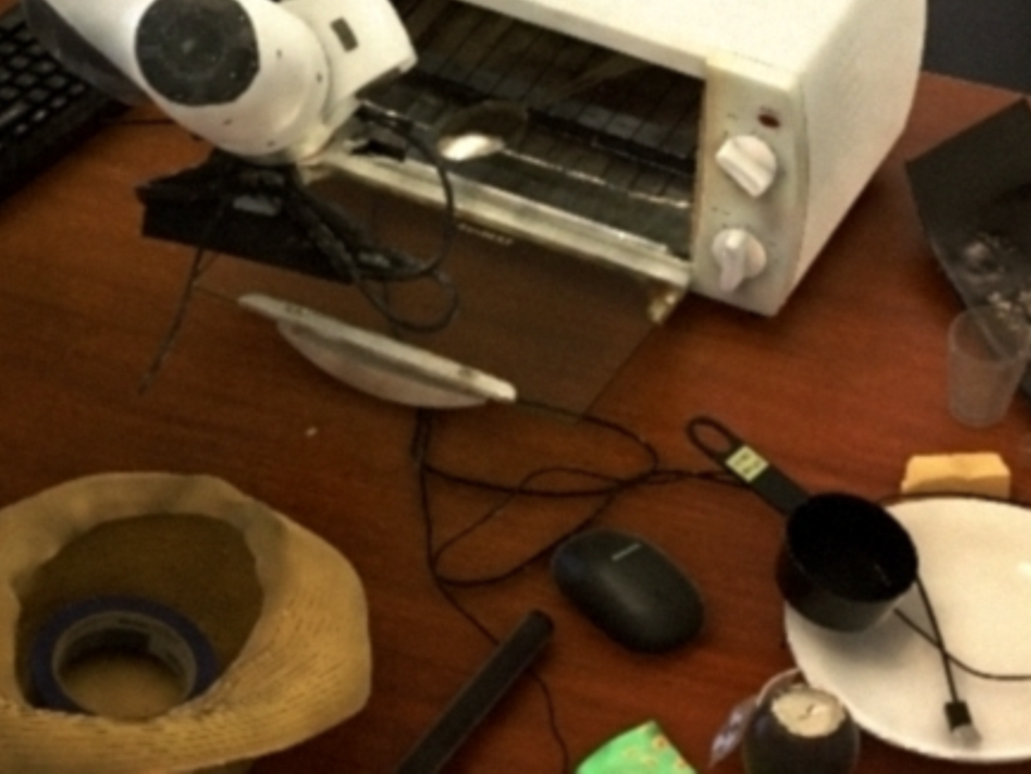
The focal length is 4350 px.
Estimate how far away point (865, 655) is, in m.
2.57
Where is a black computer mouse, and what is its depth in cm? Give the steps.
Pixel: (624, 588)
Edges: (575, 535), (687, 647)
Span in pixels = √((687 − 575)² + (647 − 535)²) = 158 px
Actual span ≈ 10.0 cm
Distance from the camera = focal length × actual span / span in pixels = 4350 × 10.0 / 158 = 275.3 cm
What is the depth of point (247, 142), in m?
2.50
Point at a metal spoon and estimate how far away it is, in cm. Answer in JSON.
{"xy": [476, 139], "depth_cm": 282.2}
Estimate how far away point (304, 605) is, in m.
2.43
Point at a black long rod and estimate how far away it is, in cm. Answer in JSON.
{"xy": [516, 646], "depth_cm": 253.6}
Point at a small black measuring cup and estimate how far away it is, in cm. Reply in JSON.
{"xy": [824, 598], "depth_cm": 253.6}
